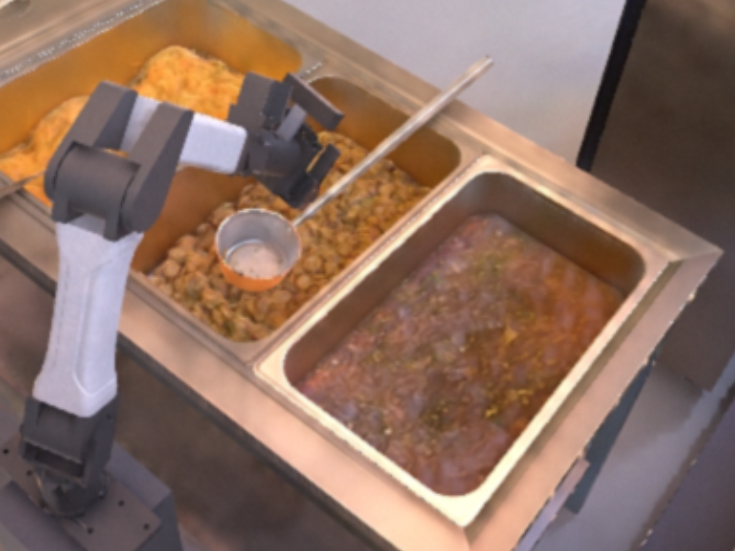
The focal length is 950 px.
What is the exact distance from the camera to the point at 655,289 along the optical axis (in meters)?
1.319

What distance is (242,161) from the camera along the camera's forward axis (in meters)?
1.101

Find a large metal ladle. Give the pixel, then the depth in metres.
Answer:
(261,249), 1.504 metres

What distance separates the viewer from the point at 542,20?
3024mm

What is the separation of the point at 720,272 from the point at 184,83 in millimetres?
1082

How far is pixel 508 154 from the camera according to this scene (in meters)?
1.467

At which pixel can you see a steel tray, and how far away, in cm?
(433, 228), 142.0 cm

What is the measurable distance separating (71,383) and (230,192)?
650 millimetres

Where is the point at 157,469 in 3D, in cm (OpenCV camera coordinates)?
(-37.0, 34.2, 175.3)

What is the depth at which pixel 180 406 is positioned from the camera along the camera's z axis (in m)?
1.835

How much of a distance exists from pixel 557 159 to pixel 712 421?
94.6 centimetres

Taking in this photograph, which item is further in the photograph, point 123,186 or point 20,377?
point 20,377

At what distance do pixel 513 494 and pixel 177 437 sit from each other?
85.9cm

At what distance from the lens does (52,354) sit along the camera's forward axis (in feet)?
3.100

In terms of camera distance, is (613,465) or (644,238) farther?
(613,465)

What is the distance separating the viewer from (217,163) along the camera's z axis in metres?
1.047

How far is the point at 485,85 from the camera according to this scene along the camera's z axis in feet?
9.167

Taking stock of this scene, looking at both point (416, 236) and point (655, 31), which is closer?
point (416, 236)

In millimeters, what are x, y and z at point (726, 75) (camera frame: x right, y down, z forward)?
(610, -339, 1556)
